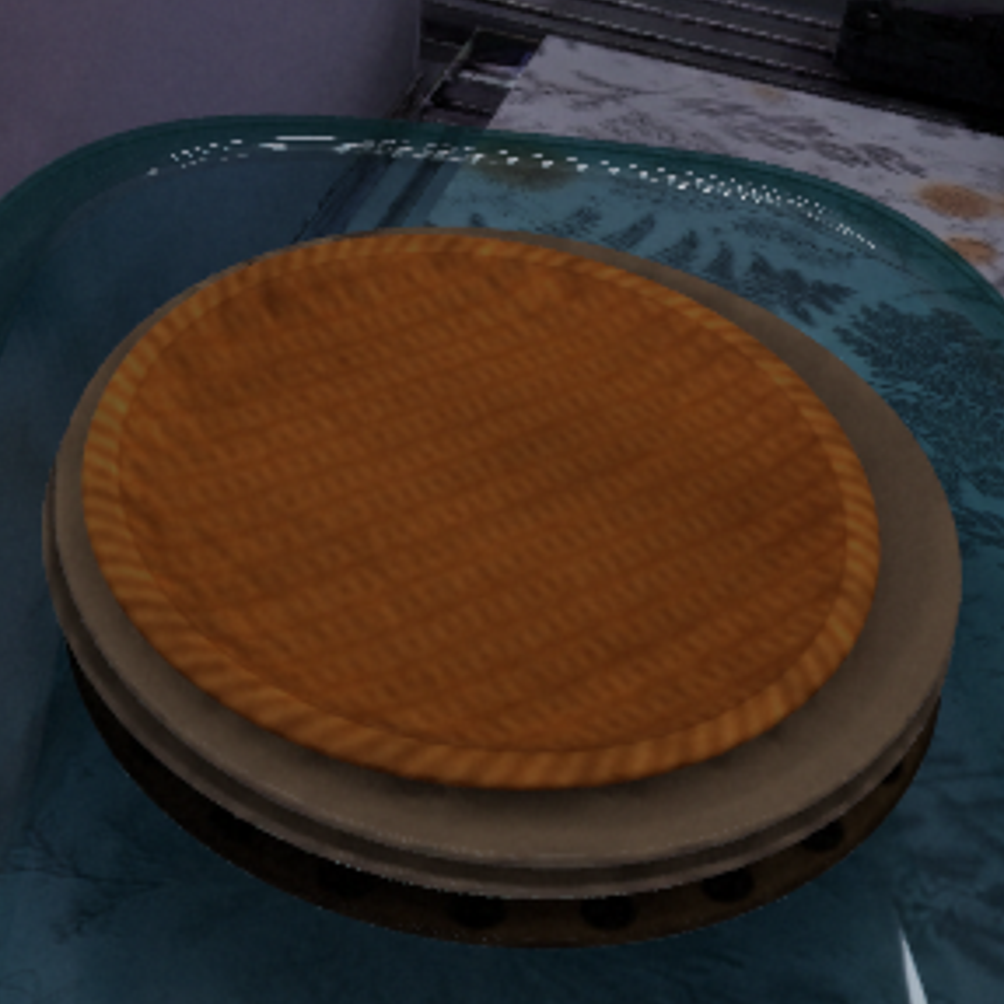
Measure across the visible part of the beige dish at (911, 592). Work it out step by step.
Real span ≈ 19.4 cm
Edges: (60, 547), (957, 547)
Span in pixels = 957 - 60 = 897 px
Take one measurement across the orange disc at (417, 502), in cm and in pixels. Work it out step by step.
Real span ≈ 17.4 cm
Edges: (84, 447), (877, 580)
Span in pixels = √((877 - 84)² + (580 - 447)²) = 804 px
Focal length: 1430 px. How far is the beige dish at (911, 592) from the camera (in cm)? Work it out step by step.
Depth = focal length · real span / span in pixels = 1430 · 19.4 / 897 = 30.9 cm
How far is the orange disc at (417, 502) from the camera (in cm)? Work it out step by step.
Depth = focal length · real span / span in pixels = 1430 · 17.4 / 804 = 30.9 cm
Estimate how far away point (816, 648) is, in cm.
29.7
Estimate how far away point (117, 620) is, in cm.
27.6
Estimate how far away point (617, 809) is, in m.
0.263
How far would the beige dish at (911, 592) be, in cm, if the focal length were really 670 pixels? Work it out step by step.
Depth = focal length · real span / span in pixels = 670 · 19.4 / 897 = 14.5 cm
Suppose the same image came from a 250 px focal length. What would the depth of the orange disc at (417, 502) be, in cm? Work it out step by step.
Depth = focal length · real span / span in pixels = 250 · 17.4 / 804 = 5.4 cm
